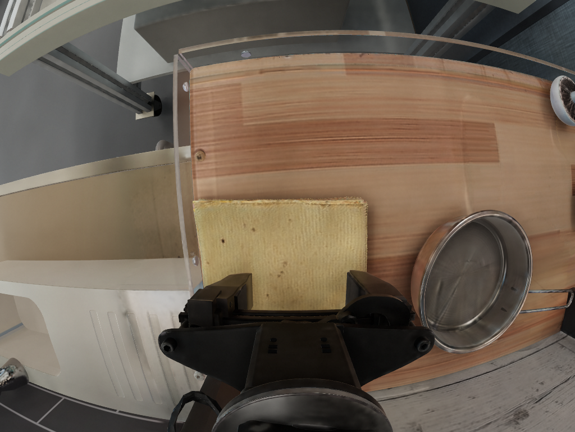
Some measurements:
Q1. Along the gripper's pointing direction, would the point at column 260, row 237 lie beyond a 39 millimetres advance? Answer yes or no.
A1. no

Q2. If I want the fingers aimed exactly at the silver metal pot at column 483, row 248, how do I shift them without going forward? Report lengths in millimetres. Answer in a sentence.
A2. Go 139 millimetres right and 14 millimetres up.

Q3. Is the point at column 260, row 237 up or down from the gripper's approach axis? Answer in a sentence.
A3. In the gripper's frame, pointing straight at the point at column 260, row 237 requires the gripper to move up.

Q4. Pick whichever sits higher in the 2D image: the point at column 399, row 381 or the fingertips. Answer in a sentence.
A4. The fingertips are higher in the 2D image.

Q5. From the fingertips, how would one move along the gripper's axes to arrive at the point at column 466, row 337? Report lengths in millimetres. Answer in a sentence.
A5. Move the gripper 124 millimetres right, 49 millimetres down and 6 millimetres forward.

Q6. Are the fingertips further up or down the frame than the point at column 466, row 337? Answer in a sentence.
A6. The fingertips are further up in the frame.

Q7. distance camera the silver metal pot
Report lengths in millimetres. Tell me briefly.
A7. Roughly 174 millimetres from the viewpoint.

